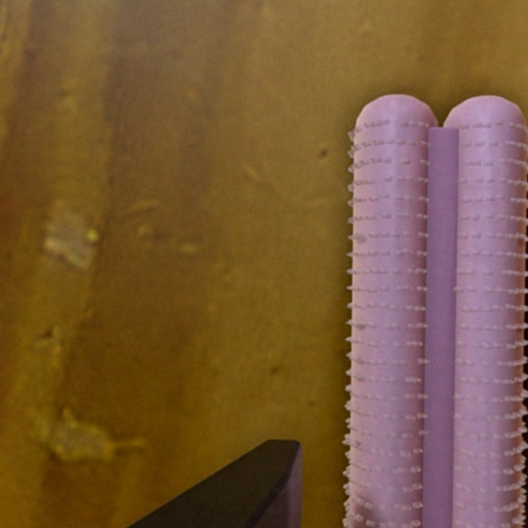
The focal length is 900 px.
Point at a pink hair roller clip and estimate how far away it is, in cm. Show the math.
Pixel: (417, 414)
Endpoints: (345, 371), (526, 374)
Apparent span = √((526 - 345)² + (374 - 371)²) = 181 px
Physical span ≈ 2.5 cm
Distance from the camera = focal length × physical span / apparent span = 900 × 2.5 / 181 = 12.4 cm
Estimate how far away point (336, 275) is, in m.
0.141
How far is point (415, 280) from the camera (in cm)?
11.8
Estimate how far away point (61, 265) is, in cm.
14.1
